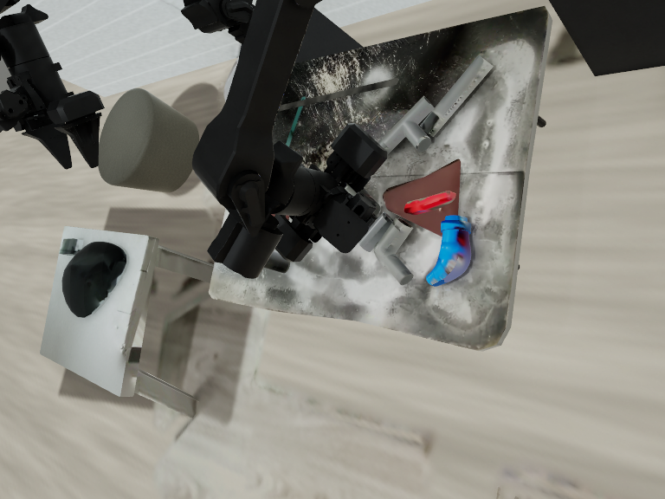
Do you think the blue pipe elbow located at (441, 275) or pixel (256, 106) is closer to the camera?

pixel (256, 106)

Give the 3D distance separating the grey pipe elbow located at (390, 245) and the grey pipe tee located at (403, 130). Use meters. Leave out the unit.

0.167

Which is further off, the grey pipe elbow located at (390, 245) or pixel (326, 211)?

grey pipe elbow located at (390, 245)

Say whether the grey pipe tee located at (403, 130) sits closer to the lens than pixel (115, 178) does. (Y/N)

Y

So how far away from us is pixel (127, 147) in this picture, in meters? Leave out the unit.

1.466

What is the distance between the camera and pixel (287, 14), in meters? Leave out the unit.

0.444

